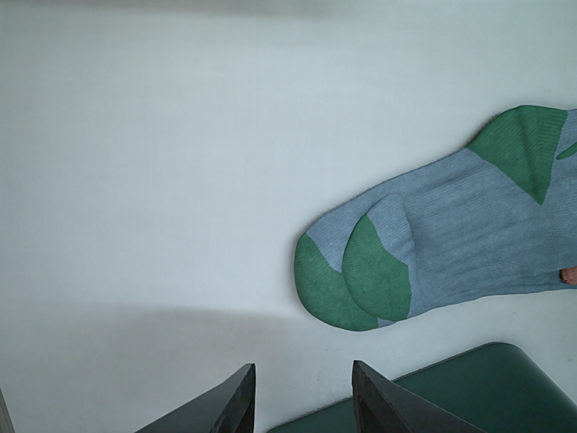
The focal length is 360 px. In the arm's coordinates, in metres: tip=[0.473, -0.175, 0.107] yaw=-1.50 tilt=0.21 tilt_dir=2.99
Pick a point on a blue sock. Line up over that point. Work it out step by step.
Blue sock: pixel (519, 200)
Going straight down, the gripper lands at: (303, 289)
Gap right in the picture ≈ 0.121 m
Gap up in the picture ≈ 0.053 m
Picture right, in the arm's axes = (cos(yaw), sin(yaw)) = (cos(-1.50), sin(-1.50)) = (0.071, -0.997)
Picture up, in the arm's axes = (-sin(yaw), cos(yaw)) = (0.997, 0.071)
Move = gap right × picture right + gap up × picture up = 0.121 × (0.071, -0.997) + 0.053 × (0.997, 0.071) = (0.061, -0.117) m
New position = tip + move = (0.473, -0.175) + (0.061, -0.117) = (0.534, -0.292) m
Distance to move = √(0.061² + (-0.117)²) = 0.132 m
Lined up to begin with (within 0.02 m)? 0.132 ≥ 0.02, so no
